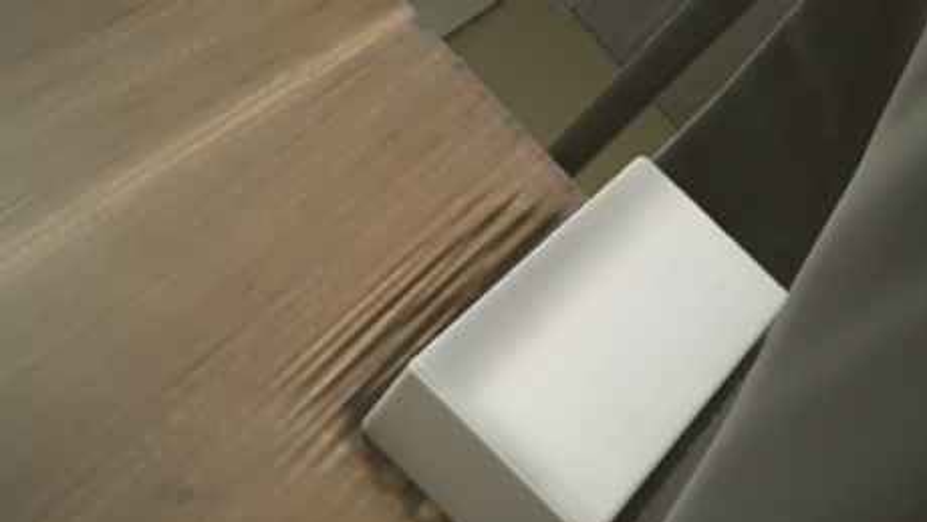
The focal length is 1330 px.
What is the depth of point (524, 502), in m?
0.39
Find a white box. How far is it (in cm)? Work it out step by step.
Location: (633, 349)
Endpoints: (496, 284), (666, 454)
Size in the image = √((666 − 496)² + (454 − 284)²) = 240 px
Physical size ≈ 7.4 cm
Depth = focal length × physical size ÷ size in the image = 1330 × 7.4 ÷ 240 = 41.0 cm
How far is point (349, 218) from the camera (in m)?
0.45
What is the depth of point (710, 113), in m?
0.55
